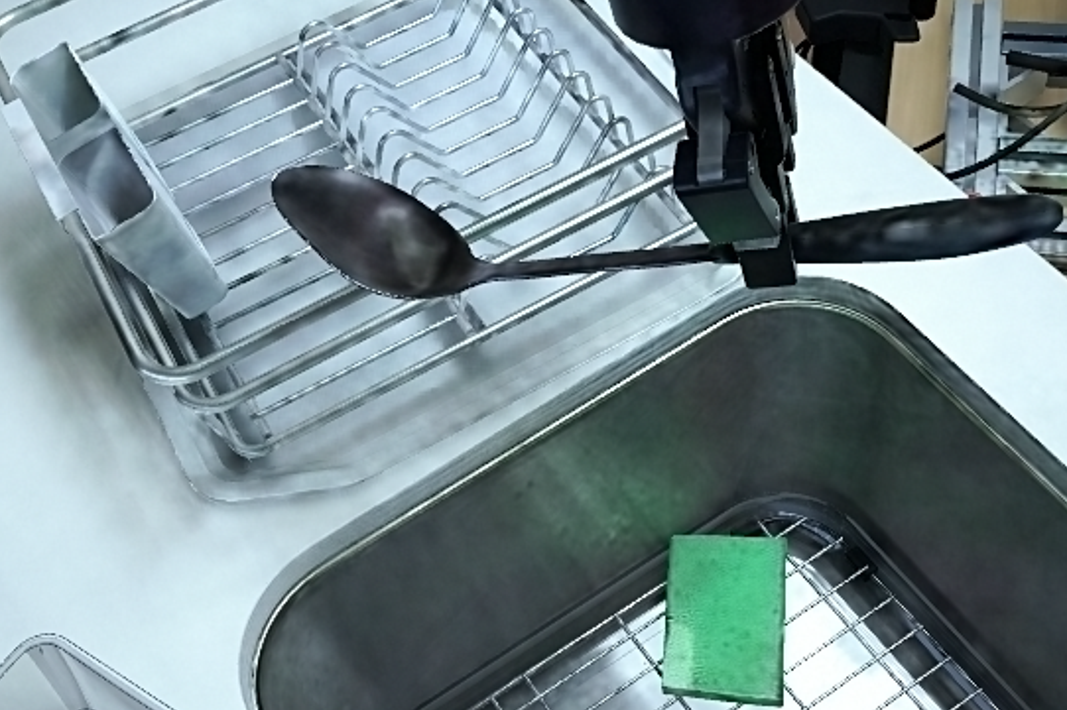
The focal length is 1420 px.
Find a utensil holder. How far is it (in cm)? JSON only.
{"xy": [107, 181], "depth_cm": 79.6}
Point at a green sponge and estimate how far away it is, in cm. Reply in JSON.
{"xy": [703, 644], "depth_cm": 92.3}
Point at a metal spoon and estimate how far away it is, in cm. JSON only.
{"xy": [404, 229], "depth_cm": 65.1}
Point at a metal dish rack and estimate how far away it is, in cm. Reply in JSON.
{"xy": [644, 144], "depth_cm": 72.2}
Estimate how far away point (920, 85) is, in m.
1.173
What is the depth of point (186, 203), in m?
0.917
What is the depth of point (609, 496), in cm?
89.3
